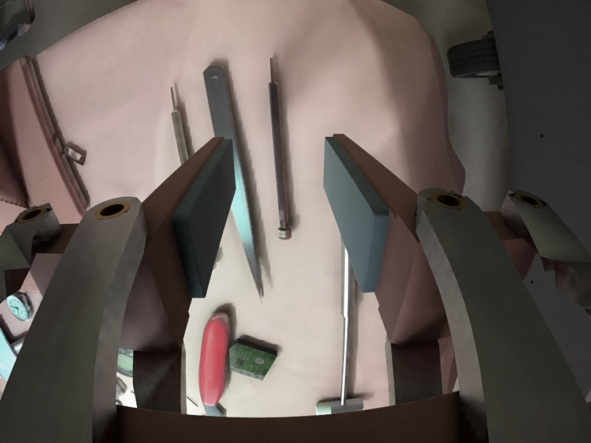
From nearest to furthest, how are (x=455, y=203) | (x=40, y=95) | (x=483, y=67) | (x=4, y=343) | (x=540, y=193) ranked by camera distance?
1. (x=455, y=203)
2. (x=40, y=95)
3. (x=4, y=343)
4. (x=540, y=193)
5. (x=483, y=67)

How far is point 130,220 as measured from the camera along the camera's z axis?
37mm

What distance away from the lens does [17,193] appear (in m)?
0.119

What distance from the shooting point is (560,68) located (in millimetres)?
172

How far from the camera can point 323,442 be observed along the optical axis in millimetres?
18

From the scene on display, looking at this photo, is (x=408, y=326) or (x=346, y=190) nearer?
(x=408, y=326)

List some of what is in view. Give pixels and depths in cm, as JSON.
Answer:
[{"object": "small green block", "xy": [248, 364], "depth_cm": 16.6}, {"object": "red handled knife", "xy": [219, 342], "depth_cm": 15.6}, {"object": "small screwdriver", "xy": [276, 120], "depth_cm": 12.5}, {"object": "small hammer", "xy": [326, 406], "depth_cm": 18.1}, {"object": "steel tweezers", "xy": [217, 98], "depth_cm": 12.2}, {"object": "thin pin punch", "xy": [178, 127], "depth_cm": 12.4}]

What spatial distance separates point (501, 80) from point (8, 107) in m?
0.530

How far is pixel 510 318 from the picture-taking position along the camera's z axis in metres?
0.021

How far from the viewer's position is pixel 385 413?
19 mm

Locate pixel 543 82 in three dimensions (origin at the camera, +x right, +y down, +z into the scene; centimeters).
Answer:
(23.6, -13.3, 20.0)

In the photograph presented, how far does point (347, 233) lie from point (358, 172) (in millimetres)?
15

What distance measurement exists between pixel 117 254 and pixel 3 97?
0.180 metres

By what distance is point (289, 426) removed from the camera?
19 mm

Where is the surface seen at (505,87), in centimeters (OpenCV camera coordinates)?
(23.3, -14.9, 25.8)

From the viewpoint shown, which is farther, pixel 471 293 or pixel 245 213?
pixel 245 213

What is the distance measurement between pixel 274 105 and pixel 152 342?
0.106 metres

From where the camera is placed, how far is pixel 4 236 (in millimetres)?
33
